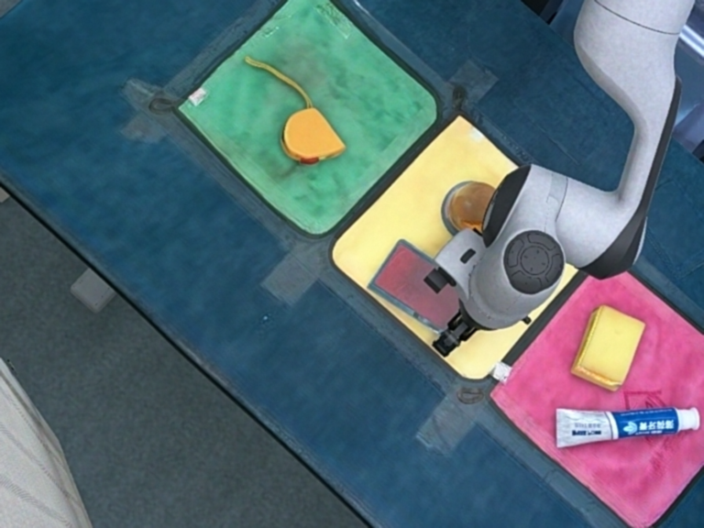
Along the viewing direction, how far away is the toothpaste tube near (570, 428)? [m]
1.75 m

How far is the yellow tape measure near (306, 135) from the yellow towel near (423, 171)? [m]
0.18 m

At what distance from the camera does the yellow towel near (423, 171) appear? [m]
1.83 m

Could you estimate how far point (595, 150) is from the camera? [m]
1.88 m

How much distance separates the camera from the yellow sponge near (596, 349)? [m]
1.77 m

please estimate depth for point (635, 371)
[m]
1.80 m

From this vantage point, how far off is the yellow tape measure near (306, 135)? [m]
1.79 m

